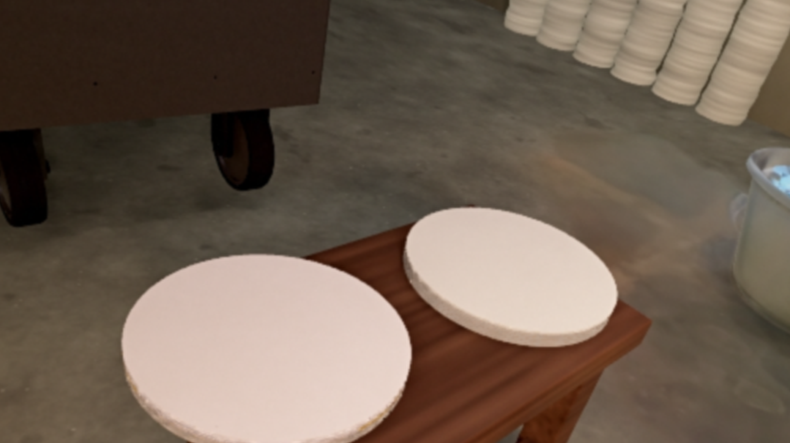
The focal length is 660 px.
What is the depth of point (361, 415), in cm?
43.8
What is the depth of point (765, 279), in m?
1.216
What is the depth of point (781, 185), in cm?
122.6
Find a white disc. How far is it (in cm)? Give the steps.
Position in the image: (328, 331)
Opposite edges: (122, 348), (411, 348)
Size in pixels = 411 − 122 = 289 px
Real size ≈ 20.1 cm
Distance = focal length × real size / size in pixels = 660 × 20.1 / 289 = 45.9 cm
